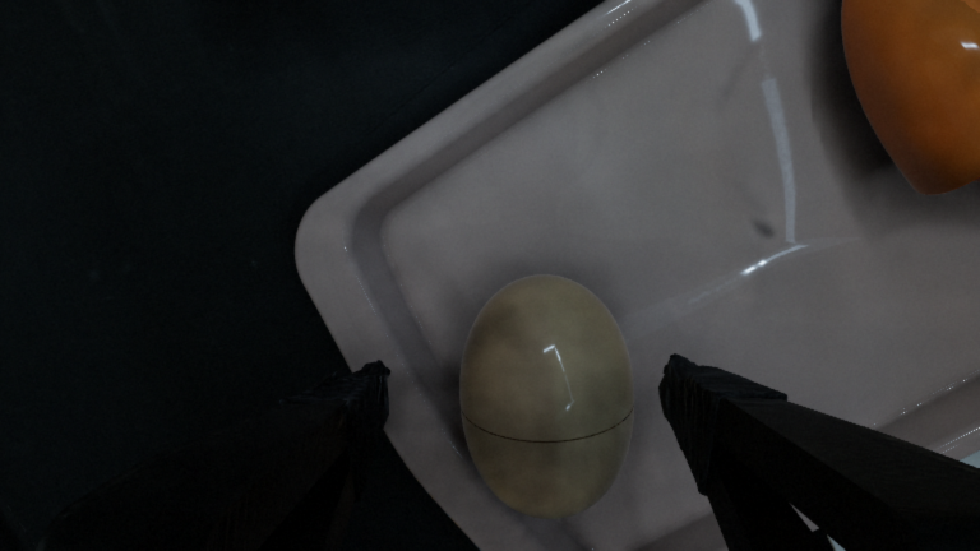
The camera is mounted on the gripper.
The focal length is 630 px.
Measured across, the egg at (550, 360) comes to 0.04 meters.
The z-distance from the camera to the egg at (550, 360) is 0.13 meters.
